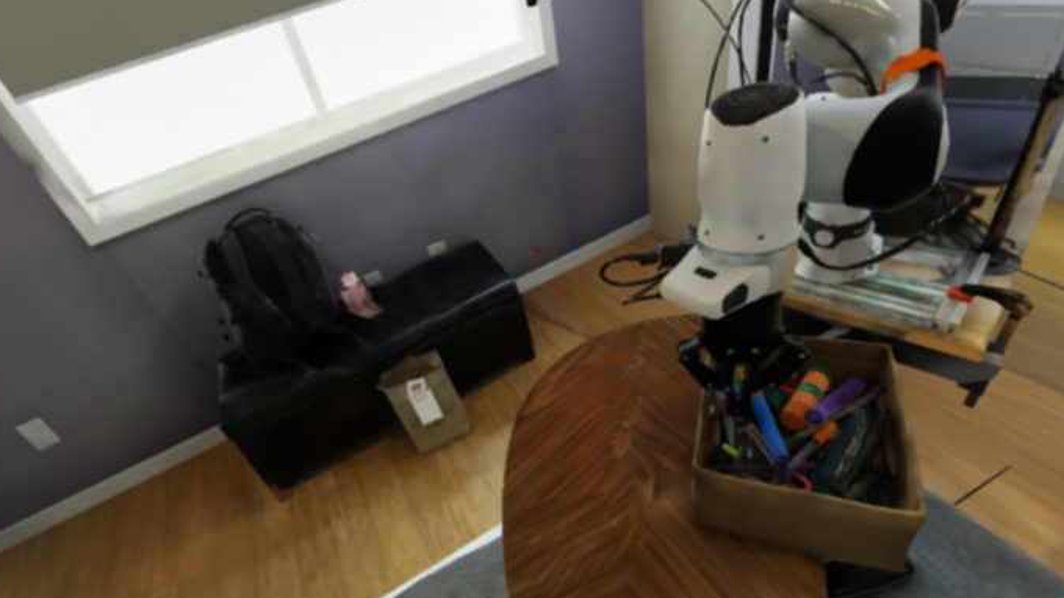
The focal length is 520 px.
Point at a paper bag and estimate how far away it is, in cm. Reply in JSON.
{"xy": [415, 378], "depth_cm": 185.0}
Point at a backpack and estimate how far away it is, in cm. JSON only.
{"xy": [265, 273], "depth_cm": 185.3}
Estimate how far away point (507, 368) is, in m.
2.20
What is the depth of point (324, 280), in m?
2.02
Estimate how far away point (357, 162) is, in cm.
201.7
